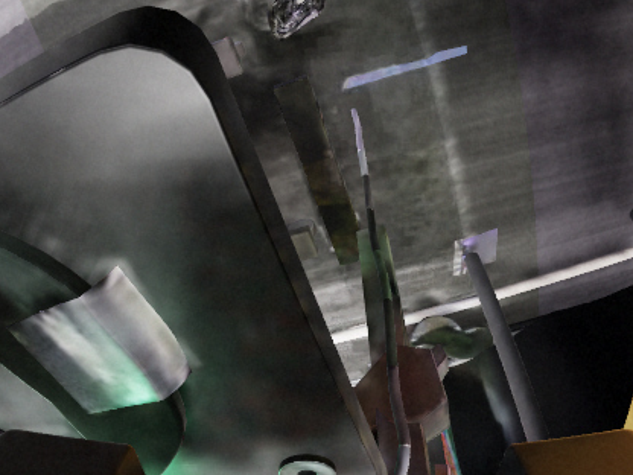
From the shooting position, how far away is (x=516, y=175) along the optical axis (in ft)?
3.350

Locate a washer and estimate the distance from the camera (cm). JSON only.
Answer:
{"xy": [320, 474], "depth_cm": 15.5}

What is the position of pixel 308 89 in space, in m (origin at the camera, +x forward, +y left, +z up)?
(0.829, 0.015, 0.264)

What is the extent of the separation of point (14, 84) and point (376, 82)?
2.915 feet

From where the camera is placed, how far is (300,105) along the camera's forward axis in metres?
0.846

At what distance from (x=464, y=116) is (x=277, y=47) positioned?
1.324ft

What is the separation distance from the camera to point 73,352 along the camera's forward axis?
4.43 inches

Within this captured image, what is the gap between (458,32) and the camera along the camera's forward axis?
851 mm

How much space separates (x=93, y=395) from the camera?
12.3 centimetres

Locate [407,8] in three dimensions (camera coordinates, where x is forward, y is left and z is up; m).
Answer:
(0.829, -0.168, 0.434)

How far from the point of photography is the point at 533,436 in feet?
2.316

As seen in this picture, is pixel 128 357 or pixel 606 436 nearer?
pixel 606 436

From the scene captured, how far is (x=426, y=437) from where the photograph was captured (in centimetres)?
20.9

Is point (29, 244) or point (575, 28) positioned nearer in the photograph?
point (29, 244)

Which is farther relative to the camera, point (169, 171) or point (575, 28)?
point (575, 28)

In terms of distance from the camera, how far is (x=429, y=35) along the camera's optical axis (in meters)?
0.857

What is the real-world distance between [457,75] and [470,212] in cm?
32.9

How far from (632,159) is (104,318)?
3.981ft
